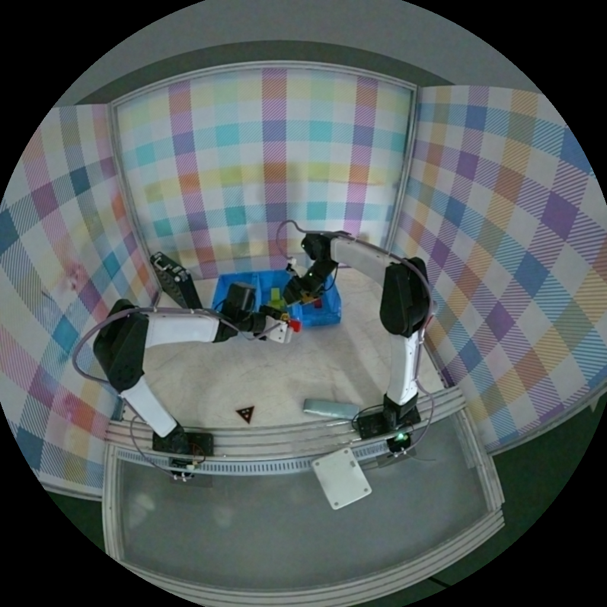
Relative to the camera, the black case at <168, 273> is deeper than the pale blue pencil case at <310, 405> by 12 cm.
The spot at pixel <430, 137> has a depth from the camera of 57 cm.
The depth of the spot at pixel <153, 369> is 64 cm.
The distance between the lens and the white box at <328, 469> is 44 cm.
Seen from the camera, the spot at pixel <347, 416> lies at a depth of 55 cm.
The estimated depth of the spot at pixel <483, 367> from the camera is 51 cm.
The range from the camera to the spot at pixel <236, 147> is 65 cm.
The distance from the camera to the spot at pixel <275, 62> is 41 cm.
